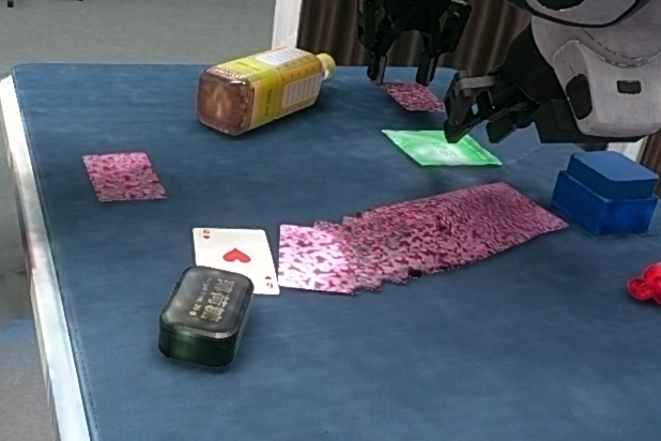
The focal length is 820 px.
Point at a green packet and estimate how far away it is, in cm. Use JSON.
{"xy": [431, 152], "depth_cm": 83.0}
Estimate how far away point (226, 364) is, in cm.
48.7
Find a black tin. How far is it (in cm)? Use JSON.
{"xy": [203, 329], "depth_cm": 48.1}
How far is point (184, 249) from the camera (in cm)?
60.7
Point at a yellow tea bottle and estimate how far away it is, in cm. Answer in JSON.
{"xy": [243, 95], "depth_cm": 79.0}
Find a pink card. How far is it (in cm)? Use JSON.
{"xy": [120, 182], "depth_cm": 69.0}
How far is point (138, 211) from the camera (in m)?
0.651
